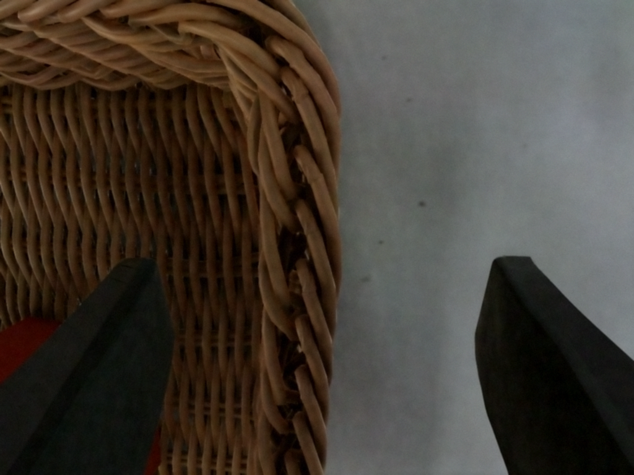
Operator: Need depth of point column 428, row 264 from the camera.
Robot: 16.9 centimetres
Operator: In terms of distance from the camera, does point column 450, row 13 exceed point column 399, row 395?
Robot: No
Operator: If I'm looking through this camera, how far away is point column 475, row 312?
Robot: 16.9 centimetres
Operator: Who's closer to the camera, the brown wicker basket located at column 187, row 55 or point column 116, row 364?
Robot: Point column 116, row 364
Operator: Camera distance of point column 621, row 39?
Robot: 13.8 centimetres
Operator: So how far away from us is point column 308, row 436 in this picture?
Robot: 12.0 centimetres
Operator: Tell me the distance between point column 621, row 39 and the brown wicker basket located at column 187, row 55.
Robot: 10.6 centimetres
